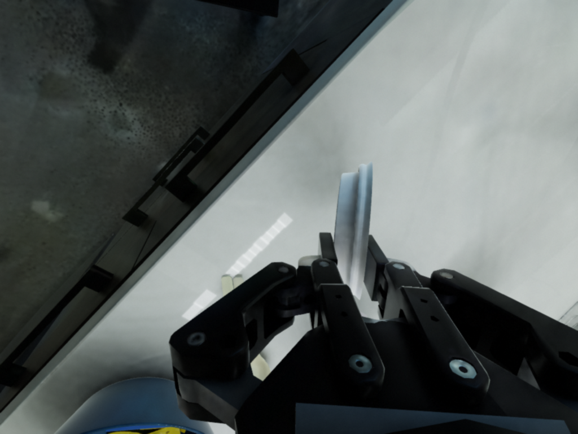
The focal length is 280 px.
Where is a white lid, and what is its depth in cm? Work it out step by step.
Position in the image: (351, 249)
Opposite edges: (334, 228), (369, 231)
Size in pixels = sqrt((369 - 334)^2 + (231 - 228)^2) = 35 px
Physical size ≈ 2.0 cm
Depth = focal length * physical size / size in pixels = 280 * 2.0 / 35 = 16.0 cm
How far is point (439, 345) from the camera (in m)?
0.075
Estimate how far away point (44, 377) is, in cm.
26.1
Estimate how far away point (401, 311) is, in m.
0.100
